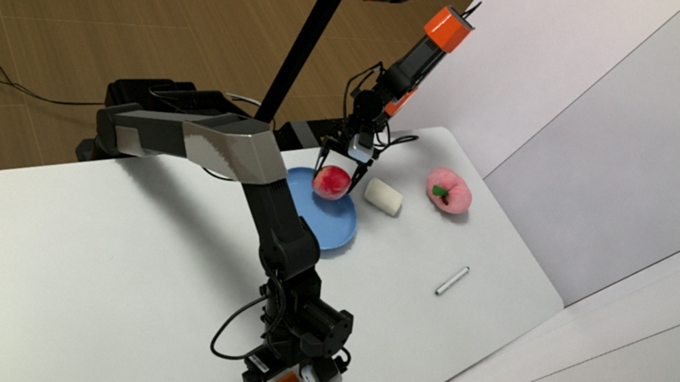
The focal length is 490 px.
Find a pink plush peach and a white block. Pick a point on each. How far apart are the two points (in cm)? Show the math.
Pink plush peach: pixel (443, 184), depth ≈ 119.1 cm
White block: pixel (381, 195), depth ≈ 112.6 cm
Offset across the image ≈ 15.7 cm
Depth offset = 119.1 - 112.6 = 6.5 cm
Distance = sqrt(offset across the image^2 + depth offset^2) = sqrt(15.7^2 + 6.5^2) = 17.0 cm
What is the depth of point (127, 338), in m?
0.734
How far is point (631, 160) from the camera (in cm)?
109.6
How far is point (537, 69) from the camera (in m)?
1.235
